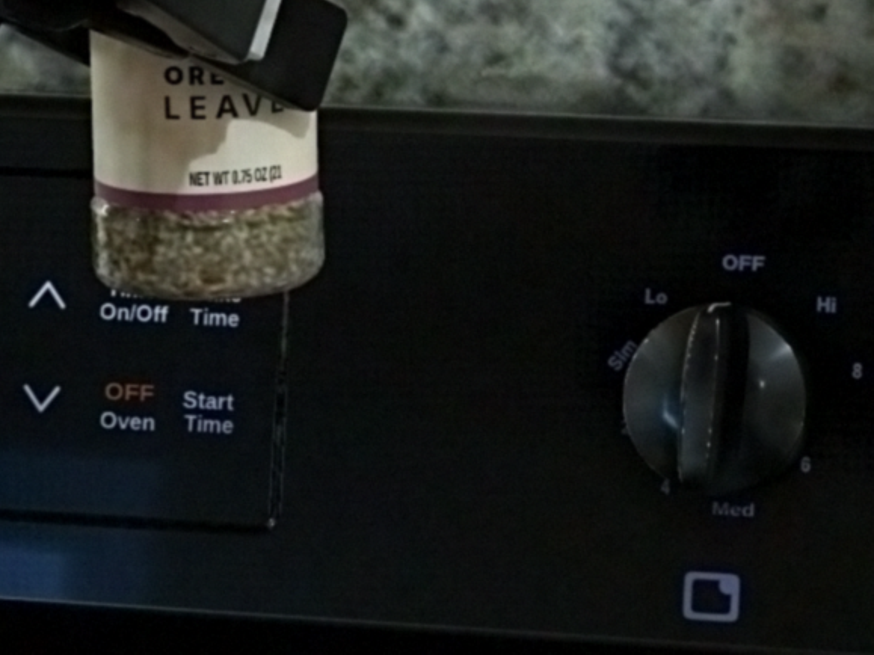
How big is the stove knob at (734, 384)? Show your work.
Real span ≈ 5.1 cm
Endpoints: (652, 467), (789, 330)
Apparent span = √((789 - 652)² + (467 - 330)²) = 194 px
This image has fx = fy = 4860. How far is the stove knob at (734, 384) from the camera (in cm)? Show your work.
Depth = focal length × real span / apparent span = 4860 × 5.1 / 194 = 127.8 cm
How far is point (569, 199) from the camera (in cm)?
130.9
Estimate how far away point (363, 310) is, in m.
1.321
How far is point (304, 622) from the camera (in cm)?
132.0
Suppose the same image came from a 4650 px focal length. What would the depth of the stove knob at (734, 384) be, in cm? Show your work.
Depth = focal length × real span / apparent span = 4650 × 5.1 / 194 = 122.2 cm
